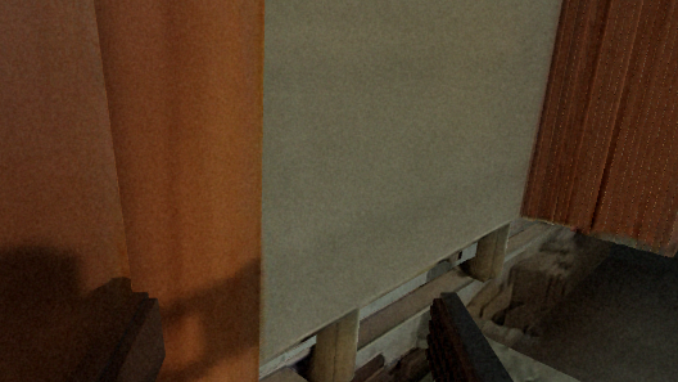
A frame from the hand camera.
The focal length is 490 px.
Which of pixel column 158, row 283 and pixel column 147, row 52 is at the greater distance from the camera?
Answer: Of pixel column 158, row 283 and pixel column 147, row 52, the one sitting further away is pixel column 158, row 283.
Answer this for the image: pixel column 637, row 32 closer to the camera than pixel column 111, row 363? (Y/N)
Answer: N
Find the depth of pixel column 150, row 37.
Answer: The distance from the camera to pixel column 150, row 37 is 5.8 inches.
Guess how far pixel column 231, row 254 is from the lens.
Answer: Pixel column 231, row 254 appears at a camera distance of 7.6 inches.
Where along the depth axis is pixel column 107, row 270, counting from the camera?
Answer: The camera sees pixel column 107, row 270 at a depth of 5.7 inches.
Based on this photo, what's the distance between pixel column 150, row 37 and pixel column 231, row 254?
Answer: As the crow flies, pixel column 150, row 37 to pixel column 231, row 254 is 3.4 inches.
